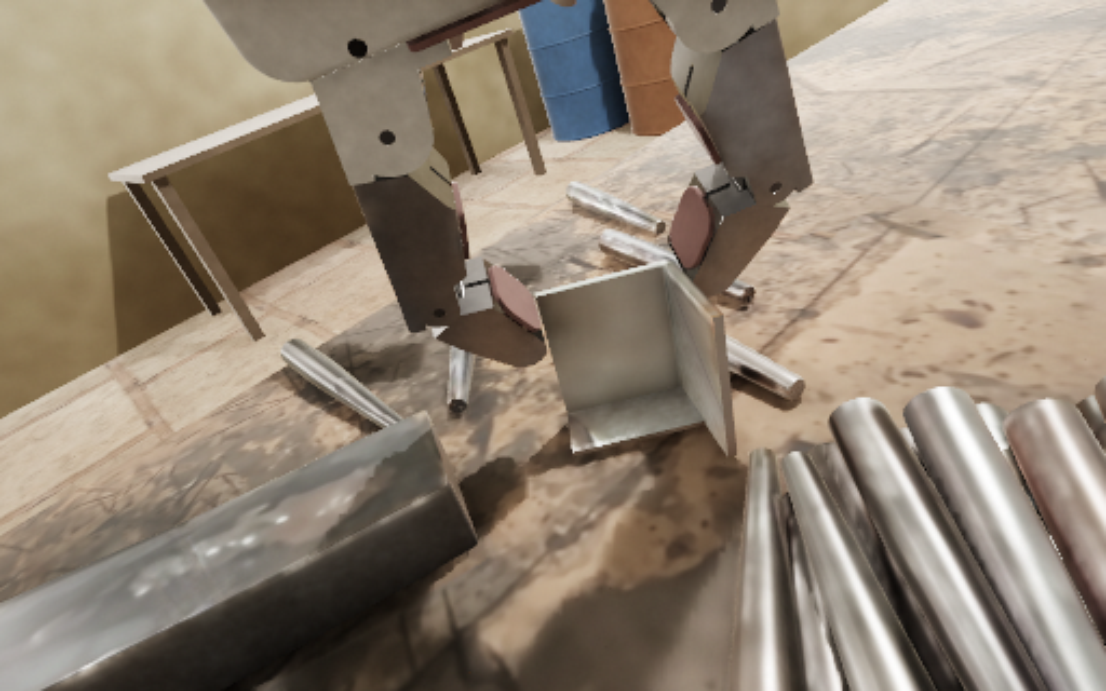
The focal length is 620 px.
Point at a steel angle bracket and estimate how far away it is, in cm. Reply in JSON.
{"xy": [646, 385], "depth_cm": 32.6}
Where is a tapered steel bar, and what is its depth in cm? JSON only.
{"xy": [1072, 633], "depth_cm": 15.2}
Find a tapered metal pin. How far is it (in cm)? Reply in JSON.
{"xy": [307, 366], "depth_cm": 44.2}
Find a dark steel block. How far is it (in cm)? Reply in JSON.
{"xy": [247, 581], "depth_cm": 24.7}
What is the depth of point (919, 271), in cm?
36.1
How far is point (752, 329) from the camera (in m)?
0.360
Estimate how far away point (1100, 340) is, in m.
0.276
